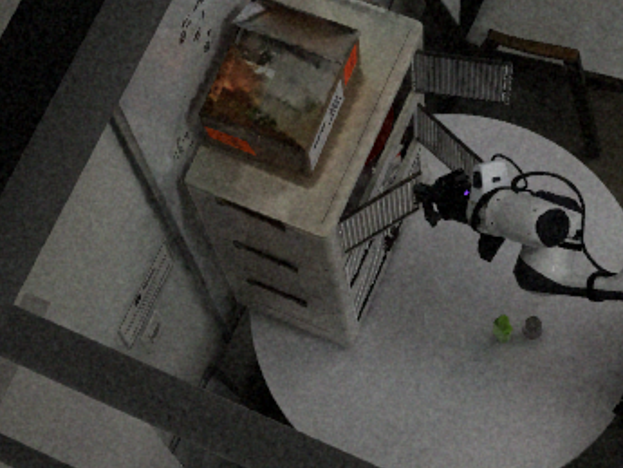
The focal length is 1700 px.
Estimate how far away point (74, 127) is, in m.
1.527
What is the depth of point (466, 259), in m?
3.949
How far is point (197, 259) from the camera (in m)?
3.582
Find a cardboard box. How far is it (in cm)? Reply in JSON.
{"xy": [278, 58], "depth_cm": 310.4}
